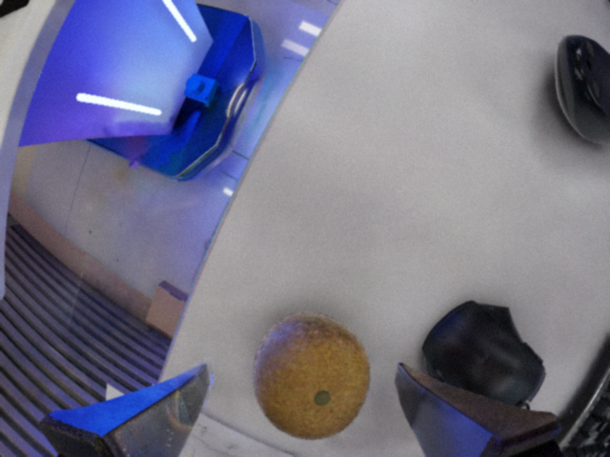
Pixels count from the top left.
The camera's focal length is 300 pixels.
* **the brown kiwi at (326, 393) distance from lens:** 9.6 centimetres
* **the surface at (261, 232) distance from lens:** 15.1 centimetres
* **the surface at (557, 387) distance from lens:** 16.9 centimetres
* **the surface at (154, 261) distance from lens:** 93.1 centimetres
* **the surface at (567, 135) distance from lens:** 13.6 centimetres
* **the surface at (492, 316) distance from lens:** 13.9 centimetres
